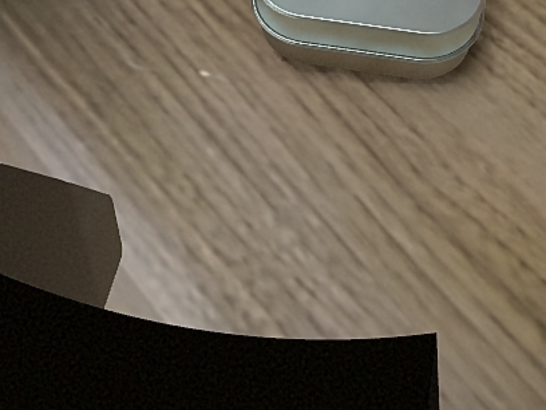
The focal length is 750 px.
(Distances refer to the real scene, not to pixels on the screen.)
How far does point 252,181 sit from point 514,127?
0.232 ft

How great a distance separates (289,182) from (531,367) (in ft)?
0.241

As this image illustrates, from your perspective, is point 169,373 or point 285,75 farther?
point 285,75

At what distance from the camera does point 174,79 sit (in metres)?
0.206

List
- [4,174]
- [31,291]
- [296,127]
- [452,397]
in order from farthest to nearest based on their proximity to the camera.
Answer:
1. [296,127]
2. [452,397]
3. [4,174]
4. [31,291]

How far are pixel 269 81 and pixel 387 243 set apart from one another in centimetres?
5.6

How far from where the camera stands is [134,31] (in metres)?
0.213

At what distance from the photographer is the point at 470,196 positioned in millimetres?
187

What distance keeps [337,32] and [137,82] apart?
0.058 meters

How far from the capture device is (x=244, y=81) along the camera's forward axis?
0.205 metres

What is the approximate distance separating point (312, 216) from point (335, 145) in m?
0.021

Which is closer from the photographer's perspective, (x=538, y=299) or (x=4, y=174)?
(x=4, y=174)

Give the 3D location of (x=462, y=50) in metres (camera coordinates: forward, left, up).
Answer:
(0.190, -0.049, 0.040)

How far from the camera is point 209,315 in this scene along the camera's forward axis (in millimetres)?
181

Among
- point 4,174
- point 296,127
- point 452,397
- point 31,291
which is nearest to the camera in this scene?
point 31,291

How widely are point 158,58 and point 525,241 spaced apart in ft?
0.360

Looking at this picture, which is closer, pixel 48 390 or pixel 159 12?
pixel 48 390

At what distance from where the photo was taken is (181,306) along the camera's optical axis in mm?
182

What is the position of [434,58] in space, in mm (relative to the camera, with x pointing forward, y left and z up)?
(189, -42, 38)

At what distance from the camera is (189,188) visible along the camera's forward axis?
19.4cm

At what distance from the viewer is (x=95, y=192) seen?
109 millimetres

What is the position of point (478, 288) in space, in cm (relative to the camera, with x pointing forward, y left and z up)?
(17.8, -4.9, -2.0)

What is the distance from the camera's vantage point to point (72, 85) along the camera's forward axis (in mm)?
208
